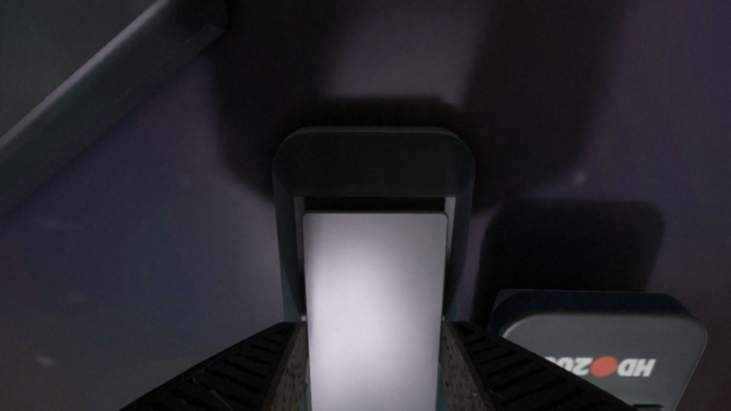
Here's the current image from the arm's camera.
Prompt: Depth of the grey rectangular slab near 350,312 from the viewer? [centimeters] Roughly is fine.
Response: Estimated at 9 cm.

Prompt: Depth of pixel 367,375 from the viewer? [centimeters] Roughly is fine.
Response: Estimated at 9 cm.

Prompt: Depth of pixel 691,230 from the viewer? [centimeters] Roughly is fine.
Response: Estimated at 12 cm.

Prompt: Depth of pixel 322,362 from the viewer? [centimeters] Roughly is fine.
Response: Estimated at 9 cm.

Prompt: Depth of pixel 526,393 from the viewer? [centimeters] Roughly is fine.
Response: Estimated at 6 cm.

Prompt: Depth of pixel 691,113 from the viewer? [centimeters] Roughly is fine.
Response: Estimated at 11 cm.

